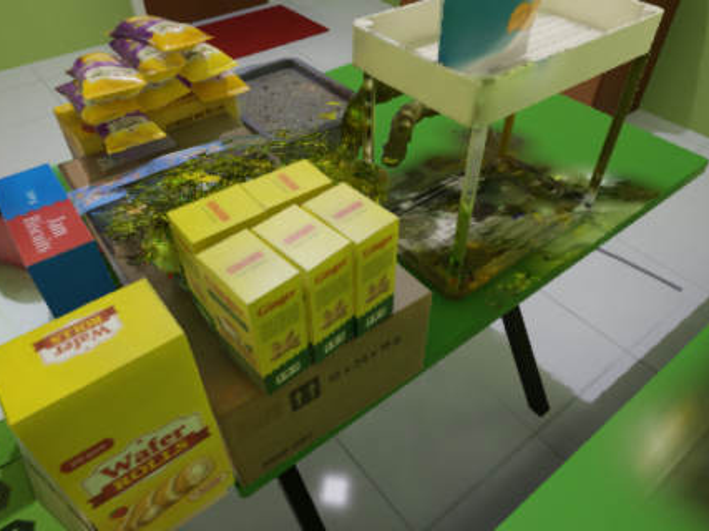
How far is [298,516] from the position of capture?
1038 mm

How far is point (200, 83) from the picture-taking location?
28.98 inches

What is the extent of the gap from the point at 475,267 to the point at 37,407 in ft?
1.796

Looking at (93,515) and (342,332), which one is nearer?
(93,515)

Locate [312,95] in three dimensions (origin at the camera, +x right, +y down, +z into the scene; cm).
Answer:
(-6.8, -28.0, 89.5)

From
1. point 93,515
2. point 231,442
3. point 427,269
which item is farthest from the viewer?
point 427,269

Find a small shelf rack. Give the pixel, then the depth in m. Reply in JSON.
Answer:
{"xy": [394, 47], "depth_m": 0.553}

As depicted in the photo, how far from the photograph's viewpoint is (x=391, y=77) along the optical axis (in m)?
0.577

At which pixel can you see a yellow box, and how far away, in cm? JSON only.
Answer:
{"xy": [266, 344], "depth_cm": 40.1}

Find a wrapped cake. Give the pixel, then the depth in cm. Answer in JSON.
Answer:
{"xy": [165, 70], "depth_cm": 65.9}

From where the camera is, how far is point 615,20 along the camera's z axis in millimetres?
674

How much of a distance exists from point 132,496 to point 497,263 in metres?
0.517

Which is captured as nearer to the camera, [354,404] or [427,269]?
[354,404]

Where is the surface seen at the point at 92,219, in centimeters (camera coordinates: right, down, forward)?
(-29.2, -5.1, 60.3)

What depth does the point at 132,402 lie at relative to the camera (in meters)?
0.347

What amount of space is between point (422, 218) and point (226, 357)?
1.382 feet

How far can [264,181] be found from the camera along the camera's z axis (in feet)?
1.518

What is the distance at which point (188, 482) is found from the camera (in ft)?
1.457

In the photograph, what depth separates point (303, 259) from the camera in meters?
0.393

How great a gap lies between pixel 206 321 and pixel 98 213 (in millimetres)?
213
